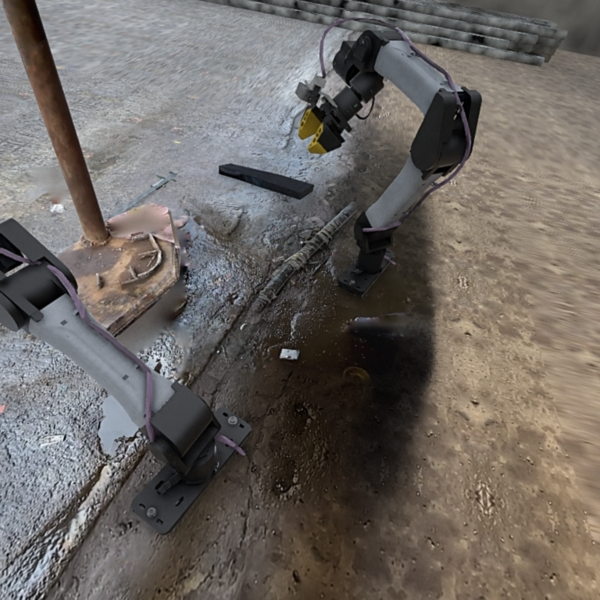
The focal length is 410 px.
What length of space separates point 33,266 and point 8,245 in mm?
57

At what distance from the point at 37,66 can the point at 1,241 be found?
302 millimetres

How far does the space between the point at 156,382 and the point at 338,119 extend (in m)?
0.643

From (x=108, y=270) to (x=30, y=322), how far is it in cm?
31.4

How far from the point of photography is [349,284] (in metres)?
0.966

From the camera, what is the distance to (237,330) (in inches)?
33.64

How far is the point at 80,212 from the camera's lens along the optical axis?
817mm

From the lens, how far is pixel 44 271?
52.7cm

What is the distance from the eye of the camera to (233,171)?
1278mm

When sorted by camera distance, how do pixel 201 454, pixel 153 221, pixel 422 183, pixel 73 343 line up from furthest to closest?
pixel 153 221, pixel 422 183, pixel 201 454, pixel 73 343

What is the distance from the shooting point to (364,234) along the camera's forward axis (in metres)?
0.937

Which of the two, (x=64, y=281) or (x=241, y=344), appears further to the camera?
(x=241, y=344)

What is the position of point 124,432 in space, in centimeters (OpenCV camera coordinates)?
(-29.1, 22.0, 67.3)

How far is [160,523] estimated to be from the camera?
577 millimetres

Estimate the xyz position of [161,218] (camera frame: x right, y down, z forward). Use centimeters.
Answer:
(-32.4, -19.0, 94.7)

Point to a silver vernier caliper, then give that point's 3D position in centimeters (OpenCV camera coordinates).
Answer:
(164, 181), at (-40.9, -35.7, 122.4)

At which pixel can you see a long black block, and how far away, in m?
[245,174], 1.267 m

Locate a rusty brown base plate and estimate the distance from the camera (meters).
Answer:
[122,245], 0.868 meters

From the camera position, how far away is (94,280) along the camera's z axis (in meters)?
0.785

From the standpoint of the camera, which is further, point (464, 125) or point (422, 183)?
point (422, 183)
